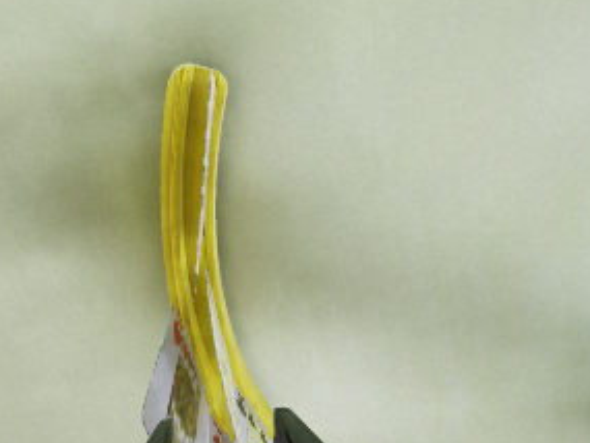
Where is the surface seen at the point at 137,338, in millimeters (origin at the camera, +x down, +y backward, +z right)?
(72, -209, -97)

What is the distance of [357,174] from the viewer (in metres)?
0.22

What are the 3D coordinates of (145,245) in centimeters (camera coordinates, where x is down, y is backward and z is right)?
(1.5, -19.8, -8.3)

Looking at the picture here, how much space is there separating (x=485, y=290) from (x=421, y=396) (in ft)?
0.27

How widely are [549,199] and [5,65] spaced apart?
0.915 feet

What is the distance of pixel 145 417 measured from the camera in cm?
9.7

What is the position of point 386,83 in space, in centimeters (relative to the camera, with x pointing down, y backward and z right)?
(-5.7, -21.2, 3.5)

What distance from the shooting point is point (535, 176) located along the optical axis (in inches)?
9.66

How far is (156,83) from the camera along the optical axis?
0.18m

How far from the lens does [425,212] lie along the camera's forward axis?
0.771 ft

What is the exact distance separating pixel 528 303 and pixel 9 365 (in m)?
0.32

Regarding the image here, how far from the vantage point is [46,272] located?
187 millimetres

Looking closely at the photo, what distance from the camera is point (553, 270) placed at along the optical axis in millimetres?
266

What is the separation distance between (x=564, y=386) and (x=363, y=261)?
0.602 feet

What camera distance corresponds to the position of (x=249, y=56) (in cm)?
19.2

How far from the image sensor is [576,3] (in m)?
0.23
